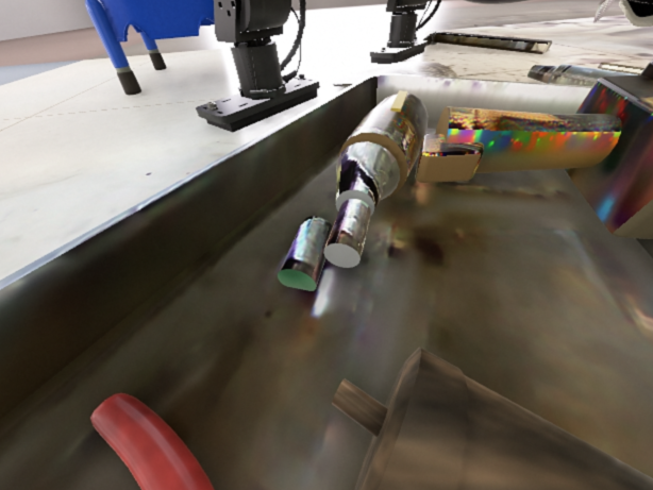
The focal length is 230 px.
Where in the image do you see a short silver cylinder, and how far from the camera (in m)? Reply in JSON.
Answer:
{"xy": [301, 276], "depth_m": 0.126}

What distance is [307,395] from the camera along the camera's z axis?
101 mm

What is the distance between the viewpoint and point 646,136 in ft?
0.402

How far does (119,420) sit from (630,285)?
0.829ft

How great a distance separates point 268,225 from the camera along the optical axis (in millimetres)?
176

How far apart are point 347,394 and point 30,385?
0.136m

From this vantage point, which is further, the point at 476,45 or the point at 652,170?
the point at 476,45

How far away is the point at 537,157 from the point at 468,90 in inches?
5.81

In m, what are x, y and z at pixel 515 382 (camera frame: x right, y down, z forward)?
(0.082, 0.059, 0.100)

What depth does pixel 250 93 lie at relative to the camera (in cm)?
32.3

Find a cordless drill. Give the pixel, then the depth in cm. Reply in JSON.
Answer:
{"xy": [613, 167], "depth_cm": 13.9}

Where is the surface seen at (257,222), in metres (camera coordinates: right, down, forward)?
(-0.052, -0.017, 0.175)

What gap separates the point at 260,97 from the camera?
327 mm

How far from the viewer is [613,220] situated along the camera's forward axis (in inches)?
5.29

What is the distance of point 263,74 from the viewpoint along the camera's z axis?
0.312 metres

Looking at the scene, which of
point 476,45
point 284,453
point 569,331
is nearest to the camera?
point 284,453

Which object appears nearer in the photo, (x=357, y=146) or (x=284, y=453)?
(x=284, y=453)

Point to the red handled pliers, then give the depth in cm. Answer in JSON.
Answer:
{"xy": [162, 452], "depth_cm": 8.0}

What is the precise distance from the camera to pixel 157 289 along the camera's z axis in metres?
0.133
